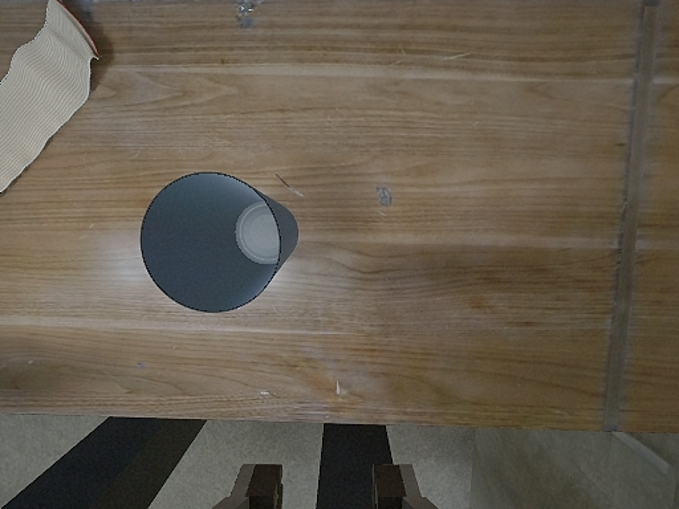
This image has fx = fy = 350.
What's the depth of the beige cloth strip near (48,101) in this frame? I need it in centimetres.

approximately 37.7 cm

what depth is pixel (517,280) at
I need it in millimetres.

approximately 393 mm

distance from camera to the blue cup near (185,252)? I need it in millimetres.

approximately 277 mm

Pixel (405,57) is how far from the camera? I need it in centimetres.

approximately 37.1 cm

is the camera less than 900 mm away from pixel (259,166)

yes

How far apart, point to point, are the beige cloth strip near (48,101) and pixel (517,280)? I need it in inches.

approximately 21.6 in

